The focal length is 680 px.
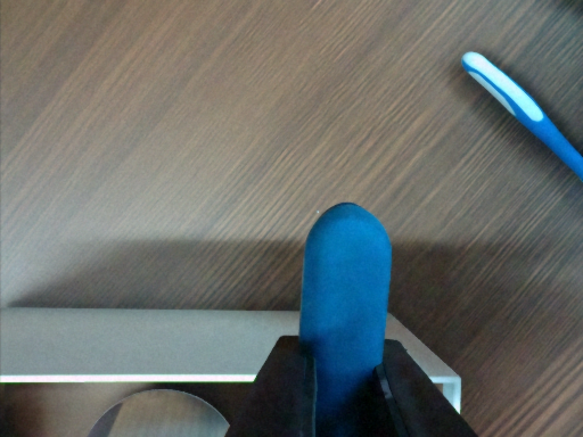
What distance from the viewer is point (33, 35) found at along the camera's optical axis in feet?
1.007

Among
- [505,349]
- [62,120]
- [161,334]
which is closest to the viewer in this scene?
[161,334]

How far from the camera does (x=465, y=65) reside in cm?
31.7

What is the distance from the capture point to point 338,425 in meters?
0.084

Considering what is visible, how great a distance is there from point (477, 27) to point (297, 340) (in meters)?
0.274

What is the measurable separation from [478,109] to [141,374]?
7.97 inches

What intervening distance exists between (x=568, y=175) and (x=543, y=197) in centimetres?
1.6

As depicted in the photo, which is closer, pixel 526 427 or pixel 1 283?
pixel 1 283

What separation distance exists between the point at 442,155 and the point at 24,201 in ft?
0.644

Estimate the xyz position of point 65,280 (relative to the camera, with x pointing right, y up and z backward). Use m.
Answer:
(-0.105, -0.029, -0.317)

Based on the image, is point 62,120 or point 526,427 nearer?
point 62,120

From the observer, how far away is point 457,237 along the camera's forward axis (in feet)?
1.089

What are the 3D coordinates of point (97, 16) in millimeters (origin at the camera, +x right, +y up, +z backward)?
(-88, 91, -309)

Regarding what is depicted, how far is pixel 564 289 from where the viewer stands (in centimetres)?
33.9

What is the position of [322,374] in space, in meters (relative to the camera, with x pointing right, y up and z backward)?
(0.004, -0.019, -0.082)

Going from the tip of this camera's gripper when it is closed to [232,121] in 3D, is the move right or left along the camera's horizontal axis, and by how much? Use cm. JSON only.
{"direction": "left", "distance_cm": 3.3}

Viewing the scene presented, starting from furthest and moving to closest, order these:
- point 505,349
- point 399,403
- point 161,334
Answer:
point 505,349, point 161,334, point 399,403

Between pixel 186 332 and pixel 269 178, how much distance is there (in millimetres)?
85

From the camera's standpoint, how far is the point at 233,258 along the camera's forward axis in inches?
12.73

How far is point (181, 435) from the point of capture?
27.3cm

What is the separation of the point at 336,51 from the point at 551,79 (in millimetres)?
105

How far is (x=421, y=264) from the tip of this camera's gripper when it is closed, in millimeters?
246

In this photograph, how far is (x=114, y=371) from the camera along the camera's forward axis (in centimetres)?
22.3

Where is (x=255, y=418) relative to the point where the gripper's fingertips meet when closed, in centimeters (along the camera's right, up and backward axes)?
(-0.9, 0.4, 2.7)

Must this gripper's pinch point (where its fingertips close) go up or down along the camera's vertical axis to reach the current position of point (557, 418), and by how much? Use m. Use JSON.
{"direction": "down", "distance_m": 0.078}

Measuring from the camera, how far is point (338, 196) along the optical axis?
0.325 meters

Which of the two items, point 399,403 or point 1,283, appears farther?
point 1,283
